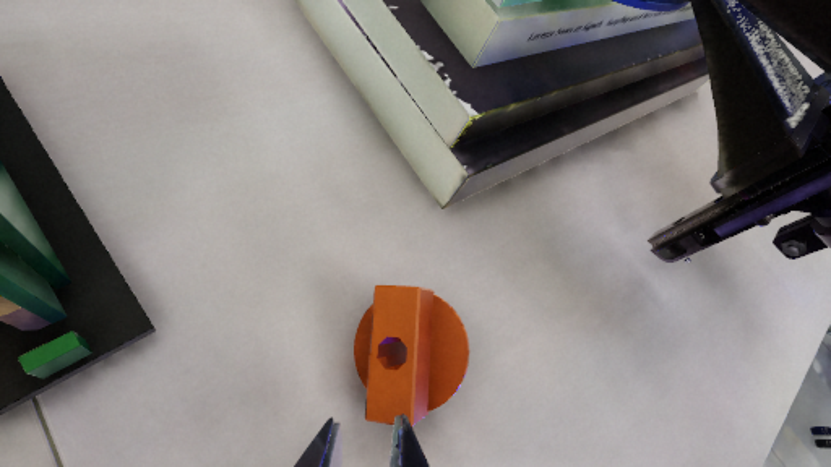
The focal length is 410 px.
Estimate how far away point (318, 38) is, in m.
0.219
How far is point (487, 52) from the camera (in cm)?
16.6
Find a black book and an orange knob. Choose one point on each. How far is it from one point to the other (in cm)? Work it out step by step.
Black book: pixel (435, 78), depth: about 16.3 cm
Orange knob: pixel (409, 355), depth: about 12.5 cm
Offset across the image: about 10.0 cm
Depth offset = 16.3 - 12.5 = 3.8 cm
Straight-line distance = sqrt(offset across the image^2 + depth offset^2) = sqrt(10.0^2 + 3.8^2) = 10.7 cm
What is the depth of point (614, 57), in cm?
21.9
